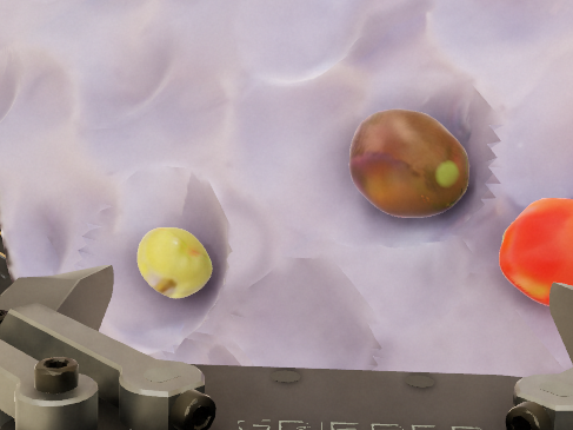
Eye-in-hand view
Prompt: I'd like to know which is nearer the camera: the point at (447, 366) or the yellow pepper at (175, 253).
Response: The point at (447, 366)

Prompt: Seen from the camera, which is farther off, the point at (45, 154) or the brownish-purple oval fruit at (417, 165)?
Response: The point at (45, 154)

Prompt: Any idea how far the red pepper at (553, 226) is from the yellow pepper at (175, 253)? Measure in centimeters.
Response: Roughly 16.0cm

Prompt: Which is at a greater distance from the camera, the red pepper at (553, 226) or the point at (366, 35)?
Response: The point at (366, 35)

Prompt: Tell me how far it is between the point at (401, 346) and the brownish-purple oval fruit at (417, 165). Measure in centimeters.
Response: Roughly 6.7cm

Prompt: Estimate the camera's range to the point at (19, 359). Measure in centimeters.
Response: Roughly 12.7cm

Prompt: Depth estimate for the point at (507, 183), please. Measure in centimeters.
Response: Roughly 34.1cm

